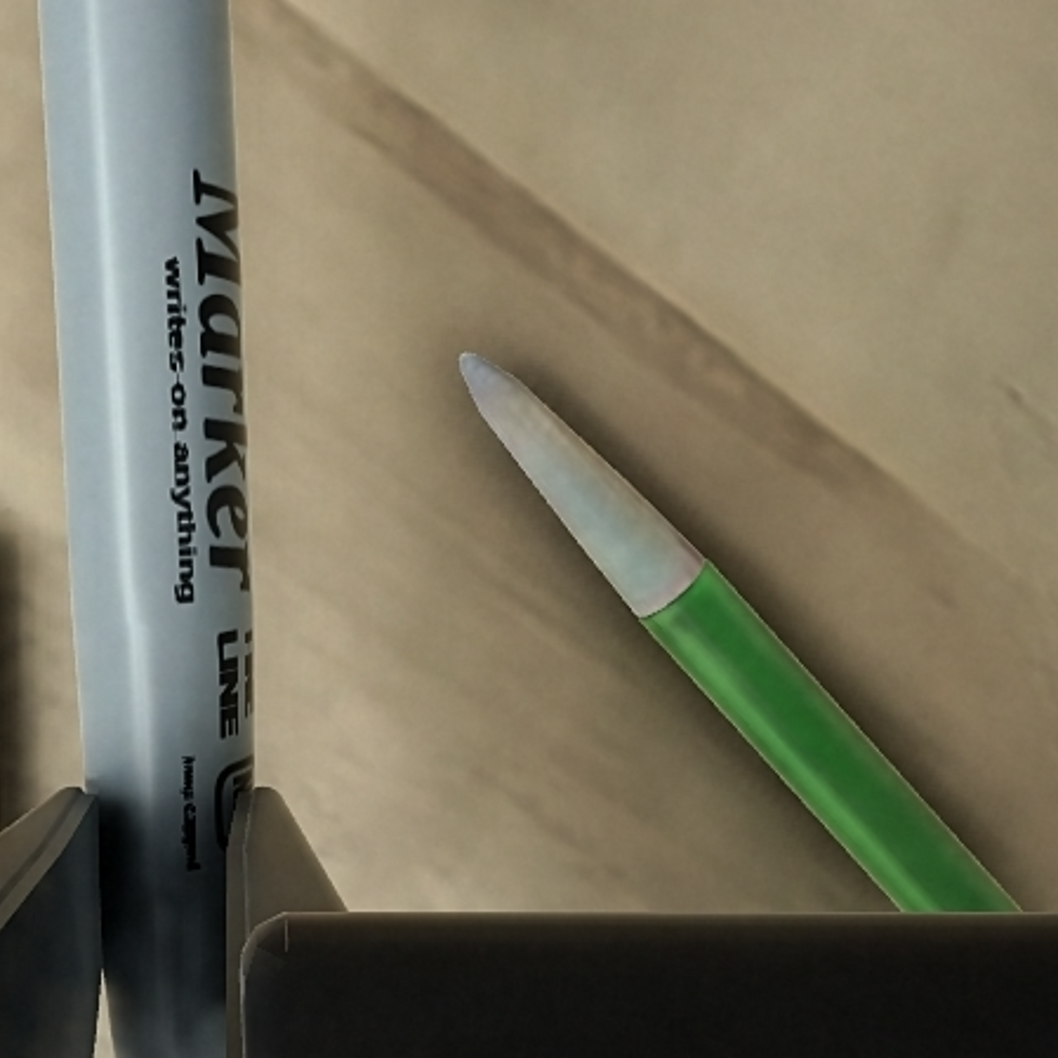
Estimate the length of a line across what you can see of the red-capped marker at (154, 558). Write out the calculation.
Actual span ≈ 1.3 cm
Edges: (68, 563), (251, 553)
Span in pixels = √((251 - 68)² + (563 - 553)²) = 183 px
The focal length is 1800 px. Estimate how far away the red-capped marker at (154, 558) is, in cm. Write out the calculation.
Distance = focal length × actual span / span in pixels = 1800 × 1.3 / 183 = 12.8 cm
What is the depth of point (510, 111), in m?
0.168
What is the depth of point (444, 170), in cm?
16.8
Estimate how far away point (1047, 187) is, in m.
0.169
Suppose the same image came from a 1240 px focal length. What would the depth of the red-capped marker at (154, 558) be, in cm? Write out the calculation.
Distance = focal length × actual span / span in pixels = 1240 × 1.3 / 183 = 8.8 cm
